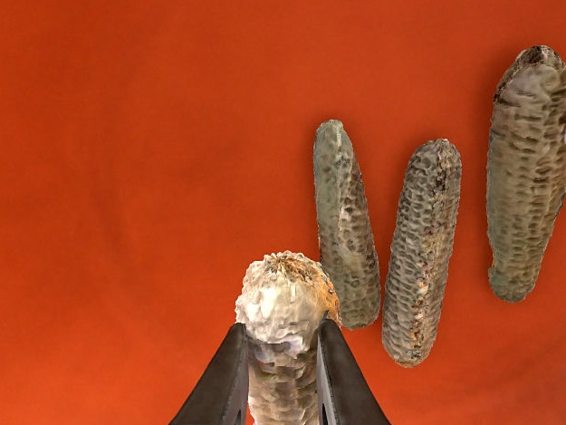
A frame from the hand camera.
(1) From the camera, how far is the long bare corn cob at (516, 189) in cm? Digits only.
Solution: 15.4
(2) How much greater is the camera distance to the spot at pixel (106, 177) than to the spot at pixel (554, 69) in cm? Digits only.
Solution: 6.4
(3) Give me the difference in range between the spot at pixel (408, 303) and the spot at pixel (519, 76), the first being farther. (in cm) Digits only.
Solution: 4.5
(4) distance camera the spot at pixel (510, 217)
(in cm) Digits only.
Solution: 16.3
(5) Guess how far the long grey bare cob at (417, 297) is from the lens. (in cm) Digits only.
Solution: 17.9
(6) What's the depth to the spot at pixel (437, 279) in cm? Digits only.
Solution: 17.7
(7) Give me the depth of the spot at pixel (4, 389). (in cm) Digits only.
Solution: 16.4
